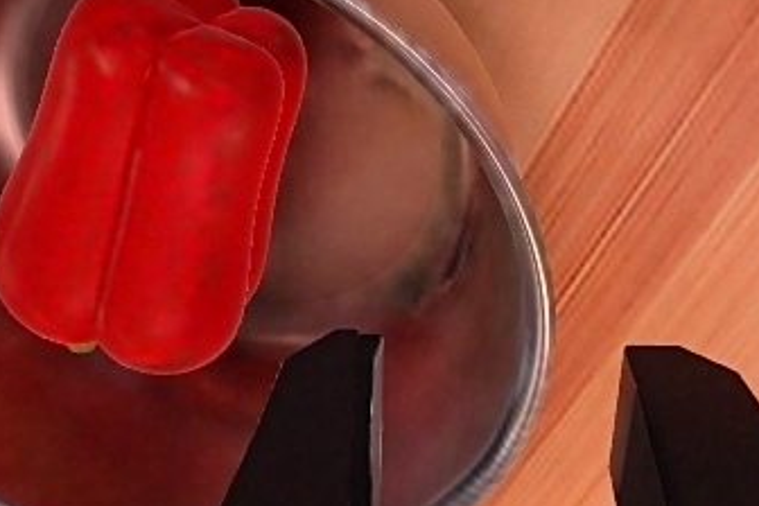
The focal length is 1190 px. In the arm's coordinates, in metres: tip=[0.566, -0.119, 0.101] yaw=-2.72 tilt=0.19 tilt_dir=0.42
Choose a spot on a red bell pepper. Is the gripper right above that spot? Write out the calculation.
Red bell pepper: pixel (177, 105)
Going straight down, the gripper lands at: (524, 296)
Error right in the picture: about -0.050 m
Error up in the picture: about 0.021 m
Picture right, in the arm's axes = (cos(yaw), sin(yaw)) = (cos(-2.72), sin(-2.72)) = (-0.912, -0.409)
Picture up, in the arm's axes = (-sin(yaw), cos(yaw)) = (0.409, -0.912)
Move = error right * picture right + error up * picture up = -0.050 * (-0.912, -0.409) + 0.021 * (0.409, -0.912) = (0.054, 0.001) m
Goal = tip + move = (0.566, -0.119) + (0.054, 0.001) = (0.620, -0.118) m
Distance to move = sqrt(0.054^2 + 0.001^2) = 0.054 m
Lined up (within 0.02 m)? 0.054 >= 0.02, so no
